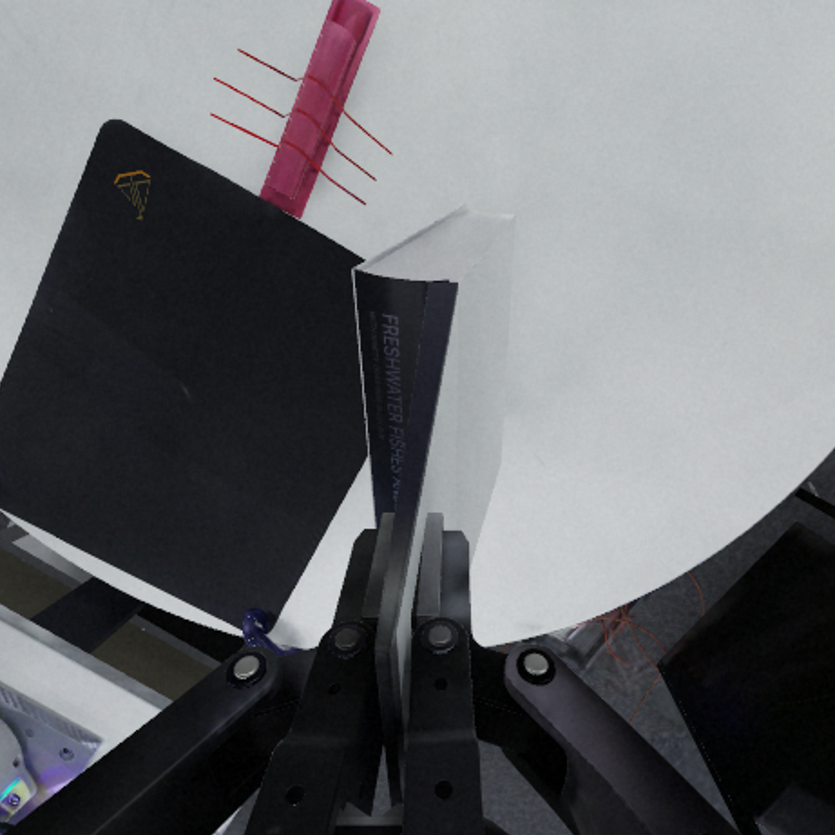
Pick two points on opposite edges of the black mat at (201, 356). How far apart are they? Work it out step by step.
Actual size ≈ 43.3 cm
Edges: (100, 559), (276, 206)
Apparent size = √((276 - 100)² + (559 - 206)²) = 394 px
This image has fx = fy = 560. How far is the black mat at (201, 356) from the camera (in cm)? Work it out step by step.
Distance from the camera = focal length × actual size / apparent size = 560 × 43.3 / 394 = 61.5 cm
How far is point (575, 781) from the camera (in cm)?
9.8
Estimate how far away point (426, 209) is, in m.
0.547
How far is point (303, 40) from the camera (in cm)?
51.7
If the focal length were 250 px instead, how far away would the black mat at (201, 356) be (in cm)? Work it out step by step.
Distance from the camera = focal length × actual size / apparent size = 250 × 43.3 / 394 = 27.5 cm
